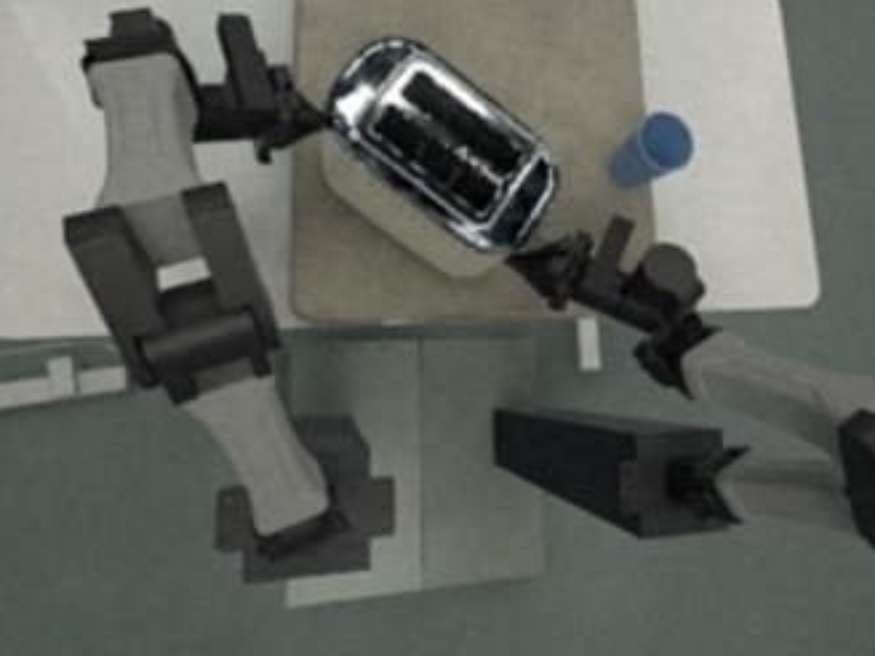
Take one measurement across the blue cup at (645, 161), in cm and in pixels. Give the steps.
Real size ≈ 11.7 cm
Endpoints: (621, 186), (685, 122)
Apparent size = √((685 - 621)² + (186 - 122)²) = 91 px
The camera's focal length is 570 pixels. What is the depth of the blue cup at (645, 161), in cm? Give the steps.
Distance = focal length · real size / apparent size = 570 · 11.7 / 91 = 73.3 cm
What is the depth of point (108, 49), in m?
0.457
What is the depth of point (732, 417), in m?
1.745
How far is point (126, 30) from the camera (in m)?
0.524
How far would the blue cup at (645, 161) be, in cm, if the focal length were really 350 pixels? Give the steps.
Distance = focal length · real size / apparent size = 350 · 11.7 / 91 = 45.0 cm
